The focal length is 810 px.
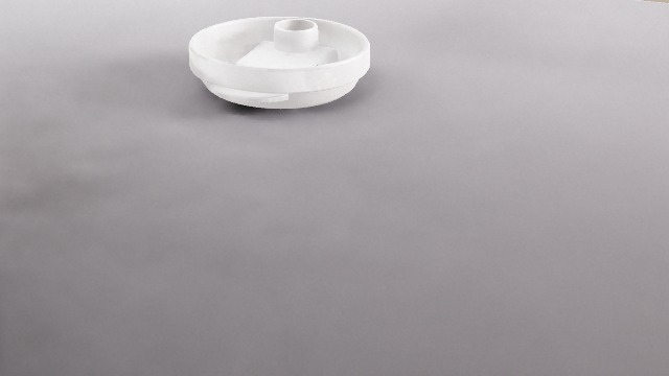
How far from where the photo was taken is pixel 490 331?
220 mm

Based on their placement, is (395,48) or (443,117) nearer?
(443,117)

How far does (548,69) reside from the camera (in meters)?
0.428

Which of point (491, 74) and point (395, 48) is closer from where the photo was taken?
point (491, 74)

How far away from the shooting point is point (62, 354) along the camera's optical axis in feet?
0.677

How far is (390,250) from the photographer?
0.257 m

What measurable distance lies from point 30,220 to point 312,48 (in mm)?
183

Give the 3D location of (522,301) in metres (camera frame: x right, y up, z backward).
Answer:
(0.054, -0.033, -0.234)

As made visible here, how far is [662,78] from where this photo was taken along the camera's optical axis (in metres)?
0.419

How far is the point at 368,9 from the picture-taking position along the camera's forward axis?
53.1 centimetres

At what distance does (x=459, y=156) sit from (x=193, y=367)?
0.523ft

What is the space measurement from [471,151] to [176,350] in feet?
0.538

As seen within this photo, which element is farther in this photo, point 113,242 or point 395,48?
point 395,48

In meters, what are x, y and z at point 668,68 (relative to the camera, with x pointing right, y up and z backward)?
(0.181, 0.065, -0.436)

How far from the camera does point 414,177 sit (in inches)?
12.04

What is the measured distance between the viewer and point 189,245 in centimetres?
25.6

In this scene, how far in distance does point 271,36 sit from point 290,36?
0.094ft
